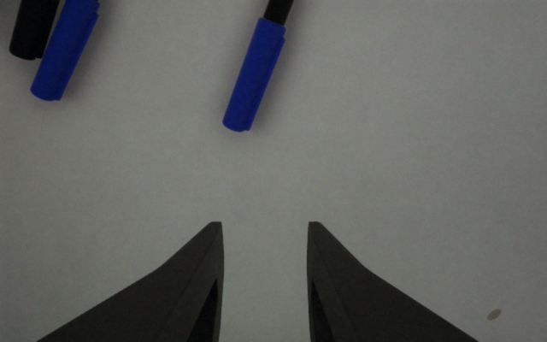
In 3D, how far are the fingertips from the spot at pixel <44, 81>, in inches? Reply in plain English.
The gap between the jaw tips and the spot at pixel <44, 81> is about 5.0 inches.
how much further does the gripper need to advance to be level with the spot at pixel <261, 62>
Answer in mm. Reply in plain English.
The fingertips would come level with the spot at pixel <261, 62> after a forward move of 87 millimetres.
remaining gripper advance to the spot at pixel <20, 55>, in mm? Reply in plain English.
The forward distance from the fingertips along the gripper's axis to the spot at pixel <20, 55> is 91 millimetres.
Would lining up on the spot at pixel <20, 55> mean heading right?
No.
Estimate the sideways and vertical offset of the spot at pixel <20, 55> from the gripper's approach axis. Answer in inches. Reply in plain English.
In the tool frame, pointing the fingers straight at the spot at pixel <20, 55> calls for a shift of 3.8 inches to the left and 0.8 inches up.
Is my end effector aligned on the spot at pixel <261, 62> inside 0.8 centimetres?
No.
